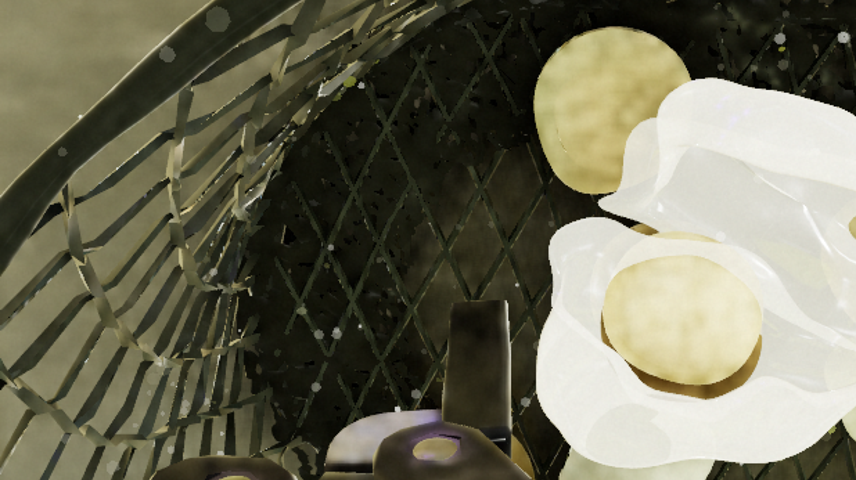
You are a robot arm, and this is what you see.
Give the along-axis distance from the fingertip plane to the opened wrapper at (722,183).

1 in

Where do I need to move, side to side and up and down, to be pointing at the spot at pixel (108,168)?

Left: 4 in, then up: 1 in

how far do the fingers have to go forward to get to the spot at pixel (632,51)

1 in

